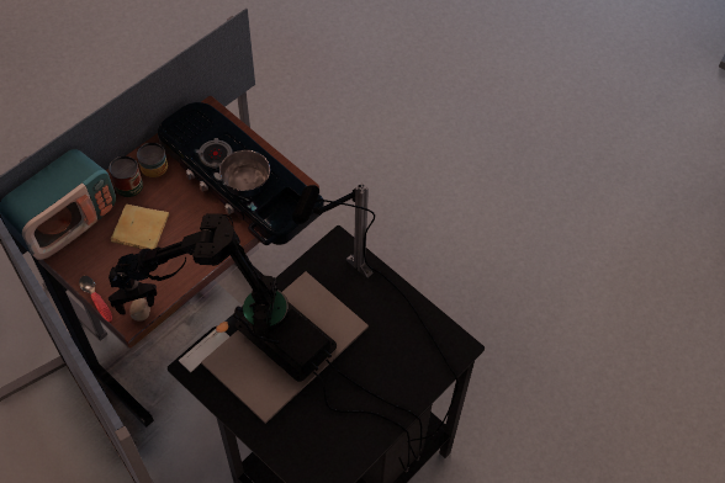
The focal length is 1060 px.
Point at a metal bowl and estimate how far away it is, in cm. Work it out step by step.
Position in the image: (252, 174)
Endpoints: (219, 173), (270, 173)
Size in pixels = 270 - 219 = 51 px
True size ≈ 11.8 cm
Depth = focal length * true size / size in pixels = 1060 * 11.8 / 51 = 245.3 cm
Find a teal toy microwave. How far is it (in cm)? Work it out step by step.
Position in the image: (73, 202)
Endpoints: (13, 236), (105, 170)
Size in pixels = sqrt((105 - 13)^2 + (236 - 170)^2) = 113 px
True size ≈ 24.8 cm
Depth = focal length * true size / size in pixels = 1060 * 24.8 / 113 = 232.6 cm
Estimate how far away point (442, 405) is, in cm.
311.0
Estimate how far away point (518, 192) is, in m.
3.540
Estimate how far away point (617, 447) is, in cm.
309.9
